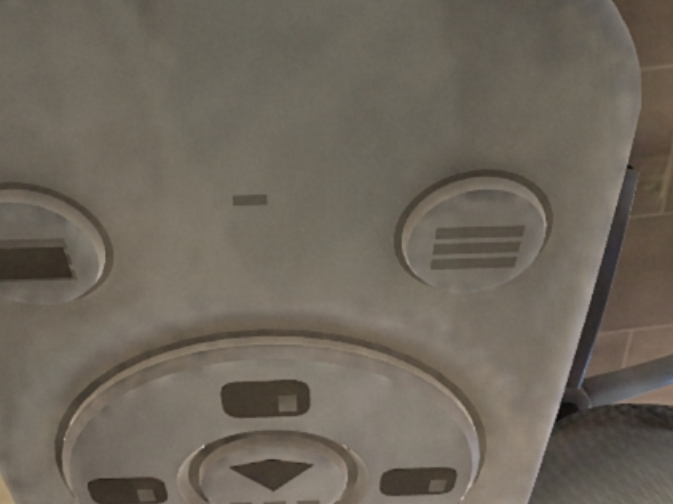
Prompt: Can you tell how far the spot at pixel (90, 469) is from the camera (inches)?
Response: The camera is 2in from the spot at pixel (90, 469).

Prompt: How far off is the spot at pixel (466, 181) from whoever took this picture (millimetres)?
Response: 33mm, roughly.

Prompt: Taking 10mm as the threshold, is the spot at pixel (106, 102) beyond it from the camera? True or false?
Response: true

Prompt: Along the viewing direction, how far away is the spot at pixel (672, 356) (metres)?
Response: I'd estimate 0.93m.

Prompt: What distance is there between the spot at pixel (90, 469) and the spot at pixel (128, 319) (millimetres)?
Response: My estimate is 14mm.

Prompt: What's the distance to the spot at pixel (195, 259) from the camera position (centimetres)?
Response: Roughly 4cm.

